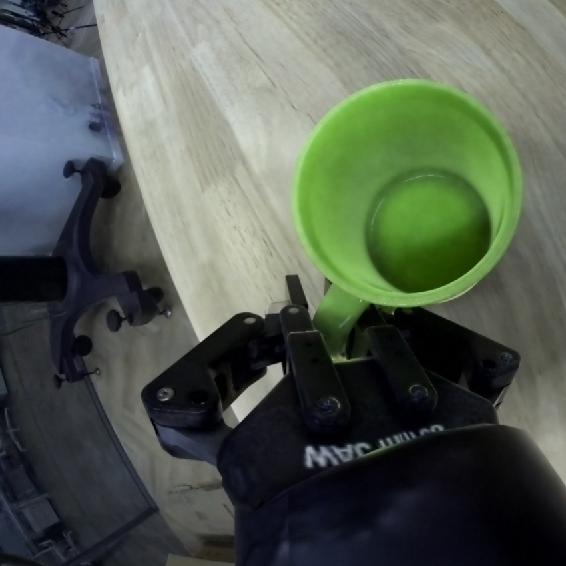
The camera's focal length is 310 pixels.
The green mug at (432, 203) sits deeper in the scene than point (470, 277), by 0.085 m.
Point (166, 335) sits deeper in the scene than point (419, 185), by 1.069 m.
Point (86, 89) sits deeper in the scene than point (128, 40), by 0.965 m.
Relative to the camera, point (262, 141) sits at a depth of 0.227 m.
